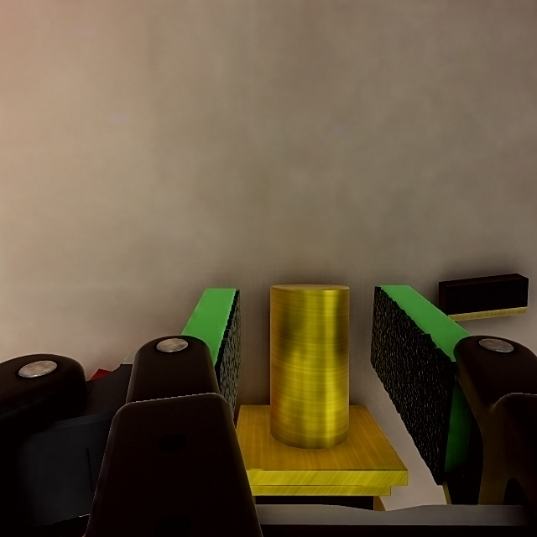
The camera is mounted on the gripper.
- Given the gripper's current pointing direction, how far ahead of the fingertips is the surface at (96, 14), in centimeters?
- Close to 1.3cm.
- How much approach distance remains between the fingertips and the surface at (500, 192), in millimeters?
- Approximately 15mm.
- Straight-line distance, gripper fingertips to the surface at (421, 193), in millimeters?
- It's 51mm.
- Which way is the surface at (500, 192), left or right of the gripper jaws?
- My answer: right.
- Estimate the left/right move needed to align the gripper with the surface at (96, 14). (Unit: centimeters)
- It comes to 5.6cm to the left.
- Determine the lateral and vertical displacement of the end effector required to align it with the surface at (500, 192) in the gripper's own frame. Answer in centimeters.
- Move 5.7cm to the right and 3.5cm up.
